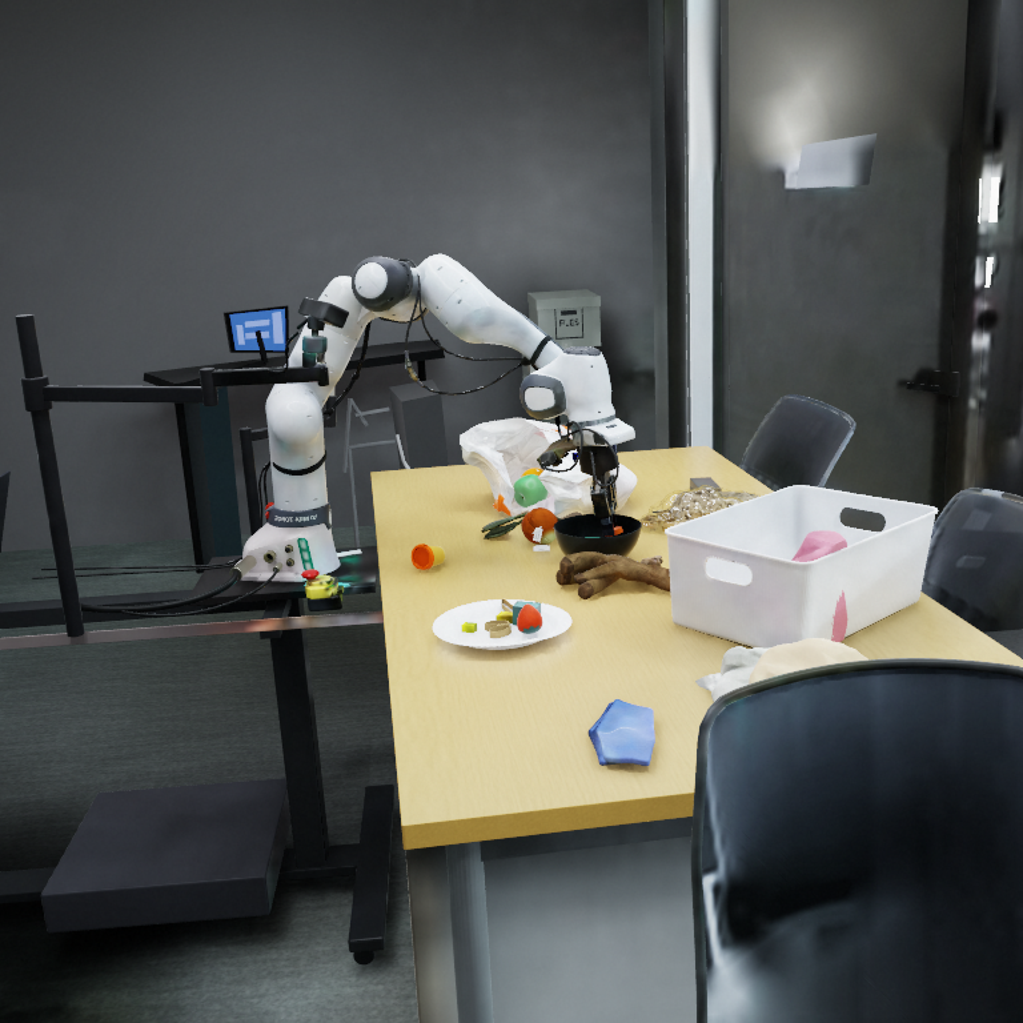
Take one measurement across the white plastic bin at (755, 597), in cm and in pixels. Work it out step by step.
Real size ≈ 42.6 cm
Edges: (670, 581), (928, 547)
Size in pixels = √((928 - 670)² + (581 - 547)²) = 260 px
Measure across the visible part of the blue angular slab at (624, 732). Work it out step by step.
Real size ≈ 8.7 cm
Edges: (587, 732), (654, 732)
Size in pixels = 654 - 587 = 67 px
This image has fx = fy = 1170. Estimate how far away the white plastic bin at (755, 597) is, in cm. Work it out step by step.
Depth = focal length × real size / size in pixels = 1170 × 42.6 / 260 = 191.7 cm
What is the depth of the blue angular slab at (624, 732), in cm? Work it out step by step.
Depth = focal length × real size / size in pixels = 1170 × 8.7 / 67 = 151.9 cm
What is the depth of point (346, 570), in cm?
248.9
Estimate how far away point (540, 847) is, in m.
1.39
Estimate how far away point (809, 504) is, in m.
2.08
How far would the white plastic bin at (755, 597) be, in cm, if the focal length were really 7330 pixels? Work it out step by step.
Depth = focal length × real size / size in pixels = 7330 × 42.6 / 260 = 1201.0 cm
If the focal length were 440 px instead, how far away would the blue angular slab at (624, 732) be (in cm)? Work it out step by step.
Depth = focal length × real size / size in pixels = 440 × 8.7 / 67 = 57.1 cm
